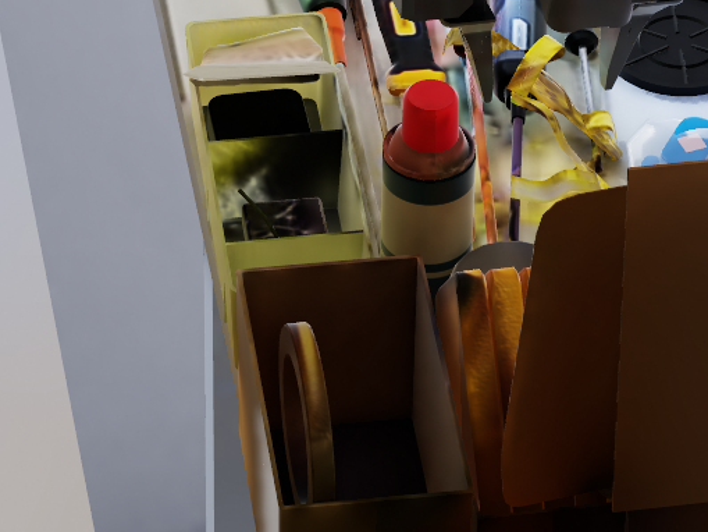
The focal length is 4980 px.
Could you work out the distance between the red handled screwdriver at (480, 124) and the brown tape roll at (312, 475)? [metres] Return JSON.
Answer:
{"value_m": 0.4}
From this vantage point, how far off is the point at (323, 165)? [metres] Return JSON.
Answer:
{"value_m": 2.8}
Can you tell how far the brown tape roll at (312, 475) is from the camera? [metres] Return JSON.
Answer:
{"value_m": 2.5}
